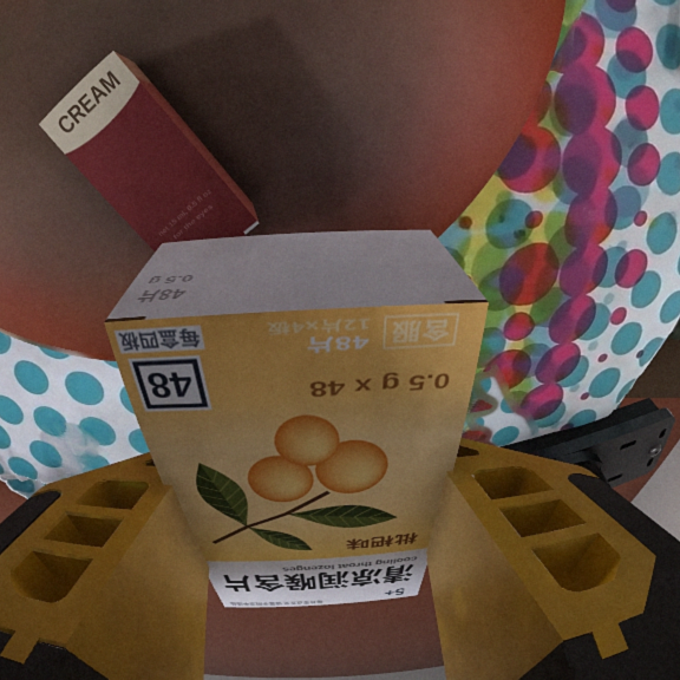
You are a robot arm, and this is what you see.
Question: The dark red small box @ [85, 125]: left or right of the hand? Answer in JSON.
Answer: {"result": "left"}

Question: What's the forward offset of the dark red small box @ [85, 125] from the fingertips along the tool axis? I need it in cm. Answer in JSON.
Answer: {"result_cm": 4}

